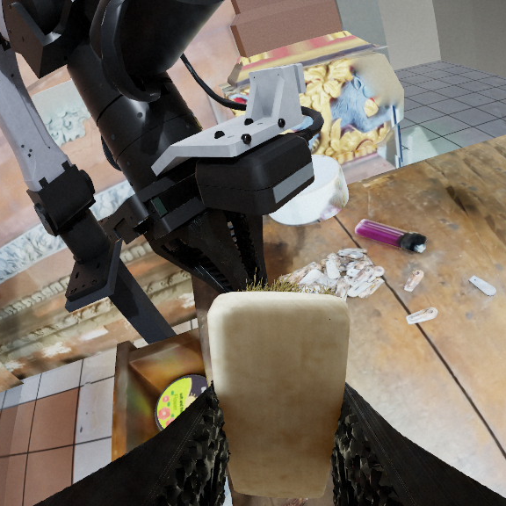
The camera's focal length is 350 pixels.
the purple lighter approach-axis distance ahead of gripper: 26.0 cm
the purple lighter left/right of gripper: right
